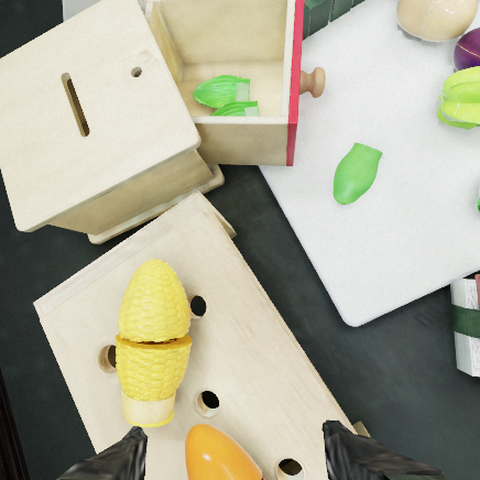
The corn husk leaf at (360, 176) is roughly 3 centimeters across.
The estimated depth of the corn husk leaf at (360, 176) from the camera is 30 centimeters.
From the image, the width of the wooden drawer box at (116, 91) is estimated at 15 centimeters.
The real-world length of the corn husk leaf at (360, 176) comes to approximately 6 centimeters.
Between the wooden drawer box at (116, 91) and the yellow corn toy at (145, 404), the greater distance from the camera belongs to the wooden drawer box.
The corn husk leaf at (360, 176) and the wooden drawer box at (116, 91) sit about 21 centimeters from each other.
